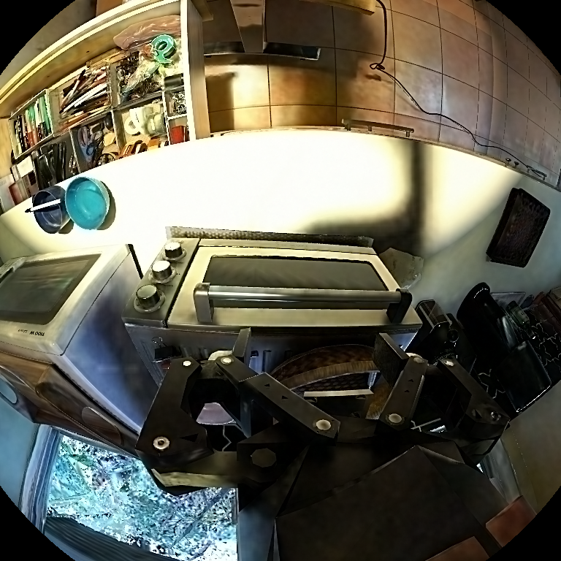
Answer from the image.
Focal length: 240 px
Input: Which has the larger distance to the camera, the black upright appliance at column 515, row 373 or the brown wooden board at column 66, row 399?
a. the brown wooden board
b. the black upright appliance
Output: b.
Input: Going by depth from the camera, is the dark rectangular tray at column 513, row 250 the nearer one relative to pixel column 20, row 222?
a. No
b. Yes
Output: a.
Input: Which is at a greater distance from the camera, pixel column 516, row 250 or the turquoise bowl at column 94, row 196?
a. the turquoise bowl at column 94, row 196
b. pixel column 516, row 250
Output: b.
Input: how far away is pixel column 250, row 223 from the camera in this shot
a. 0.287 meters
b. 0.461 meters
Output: b.
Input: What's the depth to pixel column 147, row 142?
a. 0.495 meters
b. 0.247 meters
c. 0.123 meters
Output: a.
